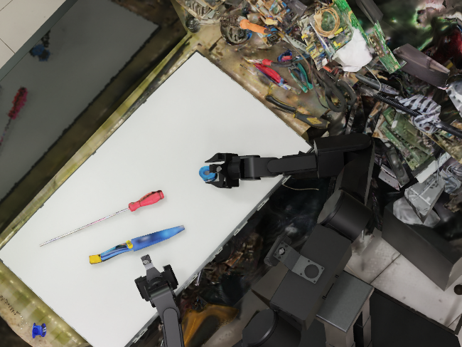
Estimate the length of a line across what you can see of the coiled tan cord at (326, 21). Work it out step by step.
Physical span ≈ 8.1 cm
Opposite edges: (314, 23), (339, 19)
Apparent span = √((339 - 314)² + (23 - 19)²) = 25 px
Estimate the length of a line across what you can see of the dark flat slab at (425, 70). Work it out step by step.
Physical span ≈ 19.3 cm
Opposite edges: (393, 49), (446, 83)
Apparent span = √((446 - 393)² + (83 - 49)²) = 63 px
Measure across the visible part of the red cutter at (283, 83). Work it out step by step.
Physical span ≈ 17.7 cm
Opposite edges: (255, 63), (299, 95)
Apparent span = √((299 - 255)² + (95 - 63)²) = 54 px
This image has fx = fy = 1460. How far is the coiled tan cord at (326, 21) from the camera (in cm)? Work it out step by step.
Depth = focal length · physical span / apparent span = 1460 · 8.1 / 25 = 473.0 cm
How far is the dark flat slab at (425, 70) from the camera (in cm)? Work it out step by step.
Depth = focal length · physical span / apparent span = 1460 · 19.3 / 63 = 447.3 cm
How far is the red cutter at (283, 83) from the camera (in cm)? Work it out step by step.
Depth = focal length · physical span / apparent span = 1460 · 17.7 / 54 = 478.6 cm
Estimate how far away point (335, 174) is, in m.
4.37
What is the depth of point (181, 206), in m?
4.51
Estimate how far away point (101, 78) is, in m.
4.54
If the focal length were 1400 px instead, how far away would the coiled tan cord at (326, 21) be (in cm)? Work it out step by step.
Depth = focal length · physical span / apparent span = 1400 · 8.1 / 25 = 453.6 cm
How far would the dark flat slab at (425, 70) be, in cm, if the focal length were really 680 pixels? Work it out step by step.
Depth = focal length · physical span / apparent span = 680 · 19.3 / 63 = 208.3 cm
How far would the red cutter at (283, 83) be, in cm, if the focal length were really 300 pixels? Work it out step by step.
Depth = focal length · physical span / apparent span = 300 · 17.7 / 54 = 98.3 cm
